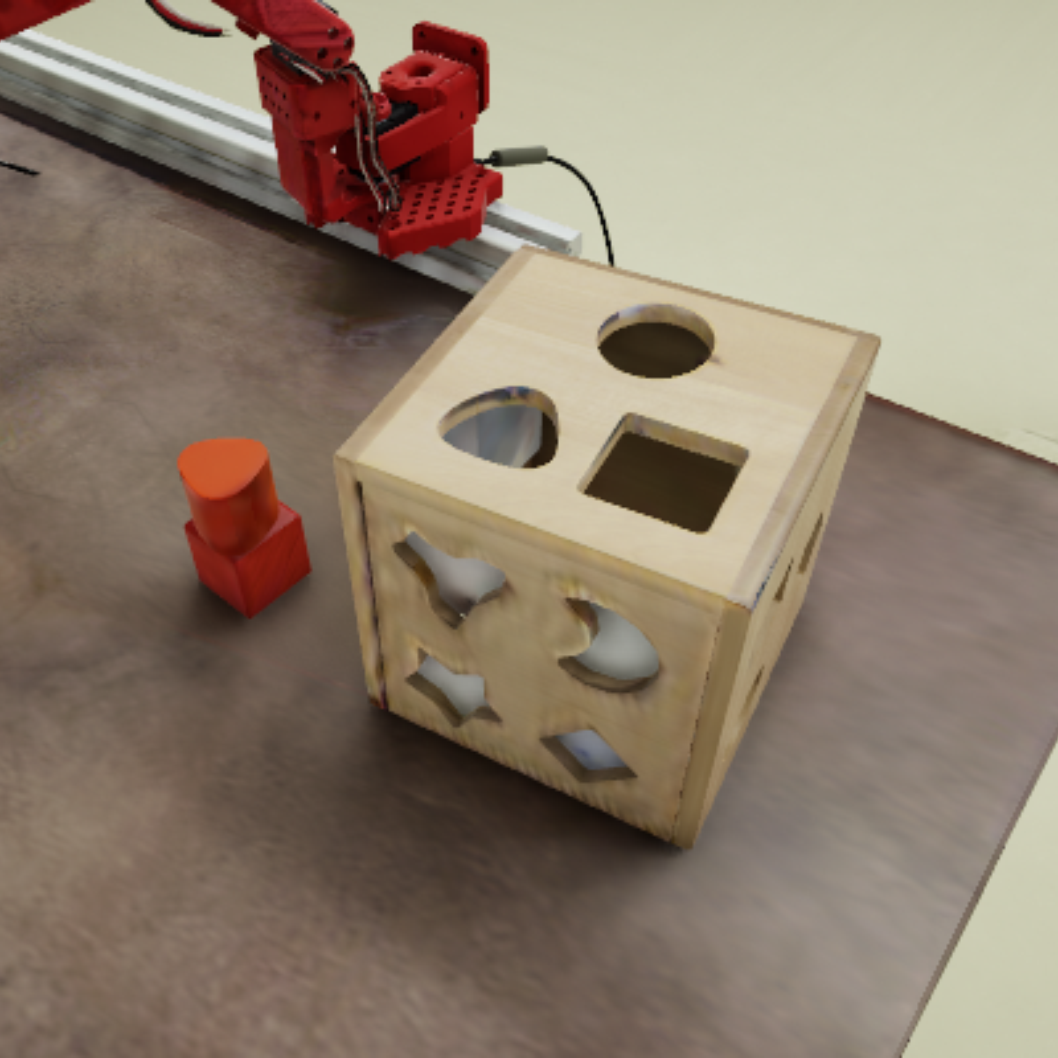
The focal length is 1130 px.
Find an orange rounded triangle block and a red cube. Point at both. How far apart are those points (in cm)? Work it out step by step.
Orange rounded triangle block: pixel (231, 527), depth ~ 46.1 cm
Red cube: pixel (249, 575), depth ~ 48.3 cm
Gap in the image plane ~ 2.1 cm
Depth gap = 48.3 - 46.1 = 2.2 cm
Total distance = sqrt(gap in the image plane**2 + depth gap**2) = sqrt(2.1**2 + 2.2**2) = 3.0 cm
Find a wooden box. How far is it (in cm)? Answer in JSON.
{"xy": [673, 392], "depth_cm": 37.3}
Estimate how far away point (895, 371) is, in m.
1.704
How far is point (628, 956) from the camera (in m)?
0.387
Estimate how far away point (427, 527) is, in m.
0.364
